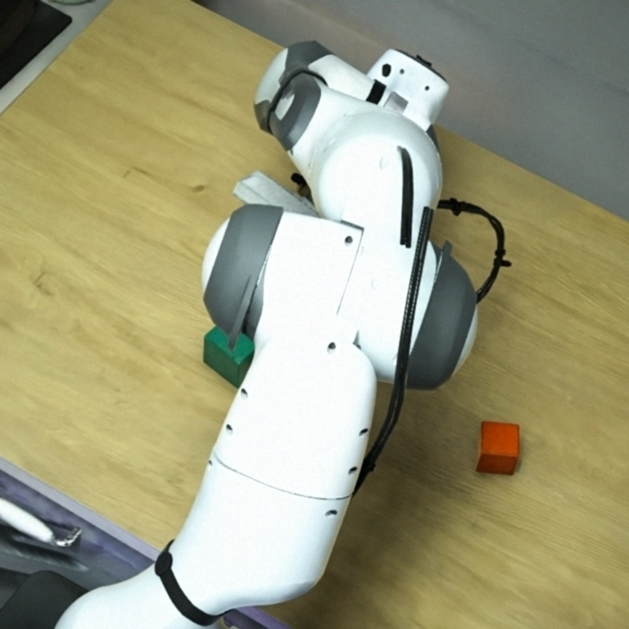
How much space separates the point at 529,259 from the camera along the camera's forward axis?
7.089 ft

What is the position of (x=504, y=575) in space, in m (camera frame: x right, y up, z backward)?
(0.188, -0.259, -1.924)

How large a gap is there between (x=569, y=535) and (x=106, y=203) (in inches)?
24.88

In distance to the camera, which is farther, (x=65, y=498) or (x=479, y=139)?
(x=479, y=139)

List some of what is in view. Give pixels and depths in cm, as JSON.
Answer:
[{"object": "orange block", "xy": [490, 459], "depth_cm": 196.7}, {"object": "flat black slab", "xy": [29, 37], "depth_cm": 252.2}]

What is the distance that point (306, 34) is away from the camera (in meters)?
2.815

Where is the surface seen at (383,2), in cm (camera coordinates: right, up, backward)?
(9.6, 43.2, -268.6)

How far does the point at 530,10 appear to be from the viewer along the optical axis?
2.556 meters

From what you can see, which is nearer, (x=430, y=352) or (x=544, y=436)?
(x=430, y=352)

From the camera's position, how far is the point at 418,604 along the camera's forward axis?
1.897m

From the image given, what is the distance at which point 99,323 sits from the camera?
206.2 cm

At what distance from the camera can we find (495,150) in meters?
2.788

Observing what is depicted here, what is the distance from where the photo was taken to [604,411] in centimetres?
204.9

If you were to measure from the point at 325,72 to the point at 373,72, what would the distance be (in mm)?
119

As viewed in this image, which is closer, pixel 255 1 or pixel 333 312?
pixel 333 312

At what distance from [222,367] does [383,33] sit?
34.08 inches

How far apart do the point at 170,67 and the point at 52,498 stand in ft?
1.923

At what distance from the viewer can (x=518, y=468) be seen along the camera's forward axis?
1999 millimetres
